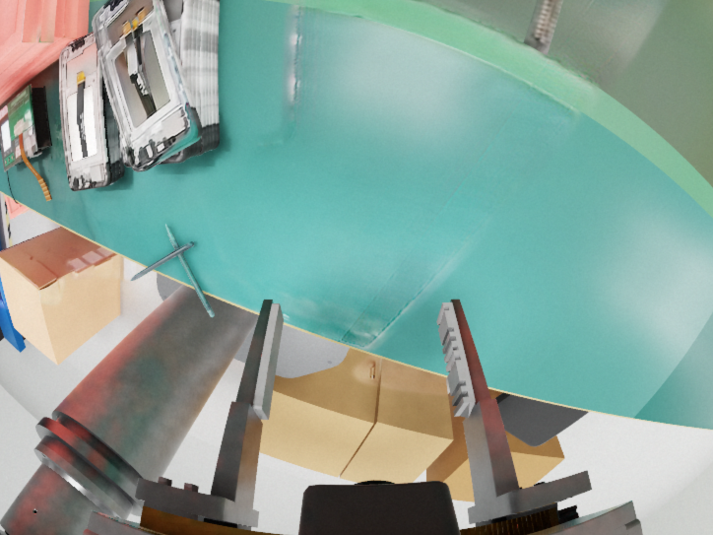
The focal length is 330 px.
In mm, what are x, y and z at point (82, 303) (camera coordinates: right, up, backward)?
(-1149, -156, -1057)

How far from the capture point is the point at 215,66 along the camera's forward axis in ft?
0.795

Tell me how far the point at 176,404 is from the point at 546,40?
0.552 meters

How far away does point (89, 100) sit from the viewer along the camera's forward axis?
22.6cm

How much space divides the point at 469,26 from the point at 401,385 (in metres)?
1.060

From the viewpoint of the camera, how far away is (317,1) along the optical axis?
8.54 inches

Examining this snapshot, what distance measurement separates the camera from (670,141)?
21.9 cm

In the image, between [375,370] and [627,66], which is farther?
[375,370]

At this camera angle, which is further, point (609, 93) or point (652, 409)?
point (652, 409)

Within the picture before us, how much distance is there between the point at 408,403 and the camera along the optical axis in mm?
1017

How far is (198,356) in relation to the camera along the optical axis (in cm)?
41.6

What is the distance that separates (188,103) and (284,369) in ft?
2.652

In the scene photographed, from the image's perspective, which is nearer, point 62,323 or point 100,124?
point 100,124

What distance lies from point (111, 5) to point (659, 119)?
52.2 cm

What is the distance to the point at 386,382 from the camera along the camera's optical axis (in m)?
1.075

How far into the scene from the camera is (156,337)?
1.266 ft

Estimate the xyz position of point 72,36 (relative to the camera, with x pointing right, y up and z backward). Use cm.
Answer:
(-31.7, 25.8, -20.8)
